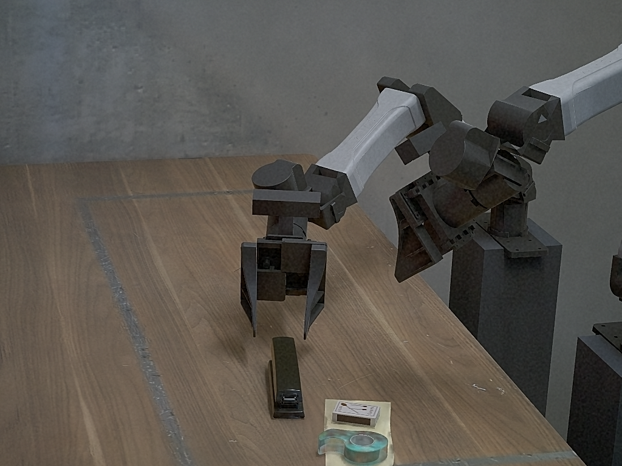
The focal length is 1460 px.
Operator: Tell me how far into the scene the green tape dispenser @ (372, 442) sits, measured from the camera. Answer in a sentence.
Robot: The camera is 172 centimetres from the green tape dispenser @ (372, 442).
Operator: Give me the range from the camera to the black stapler @ (290, 380). Tell me briefly.
Robot: About 182 centimetres.
Operator: how far away is the surface at (247, 450) from the camera in this shot
Tell me briefly.
Robot: 173 centimetres from the camera.
Operator: Camera-to-surface at (486, 335) range? Tell me briefly.
Robot: About 247 centimetres from the camera.
Operator: how far apart the green tape dispenser @ (372, 442) and the black stapler @ (290, 380)
Tell me briefly.
Robot: About 15 centimetres apart.
